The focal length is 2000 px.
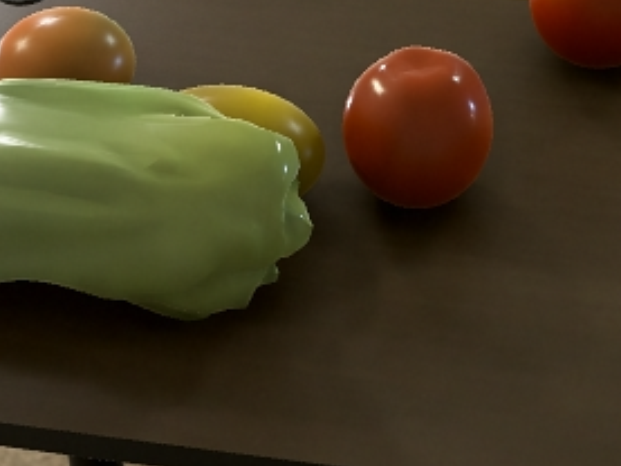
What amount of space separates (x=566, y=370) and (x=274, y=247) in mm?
110

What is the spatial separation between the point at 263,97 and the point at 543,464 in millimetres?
185

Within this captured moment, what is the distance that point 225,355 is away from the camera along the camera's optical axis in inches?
27.76

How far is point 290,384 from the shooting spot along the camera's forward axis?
69.3 centimetres

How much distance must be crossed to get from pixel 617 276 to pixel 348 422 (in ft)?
0.41

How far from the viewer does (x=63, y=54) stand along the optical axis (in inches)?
30.84

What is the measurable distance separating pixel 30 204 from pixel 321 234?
12.2cm

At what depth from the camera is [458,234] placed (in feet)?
2.47

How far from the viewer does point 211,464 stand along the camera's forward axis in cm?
67.3

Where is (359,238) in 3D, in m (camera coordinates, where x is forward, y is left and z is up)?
(0.753, -0.019, -0.002)

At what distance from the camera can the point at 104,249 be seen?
690mm

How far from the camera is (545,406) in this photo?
2.231 ft

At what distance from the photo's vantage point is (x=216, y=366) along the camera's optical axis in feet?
2.30

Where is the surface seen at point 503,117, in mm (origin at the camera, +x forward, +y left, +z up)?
(810, -78, 47)

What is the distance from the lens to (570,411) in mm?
678

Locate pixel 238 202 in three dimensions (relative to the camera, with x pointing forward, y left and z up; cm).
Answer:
(68.4, 2.4, 1.0)
